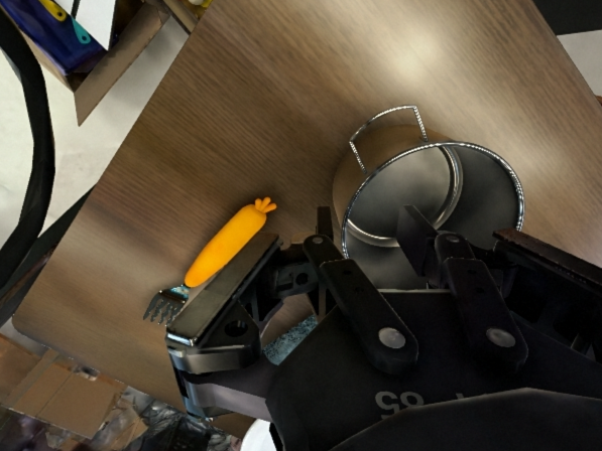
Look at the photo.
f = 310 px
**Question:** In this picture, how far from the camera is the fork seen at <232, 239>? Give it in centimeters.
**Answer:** 22.1cm.

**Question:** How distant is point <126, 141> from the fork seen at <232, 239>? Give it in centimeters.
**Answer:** 9.6cm.

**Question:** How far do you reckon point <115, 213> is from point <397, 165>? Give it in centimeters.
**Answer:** 20.9cm.

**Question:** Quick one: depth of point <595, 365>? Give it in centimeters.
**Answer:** 7.5cm.

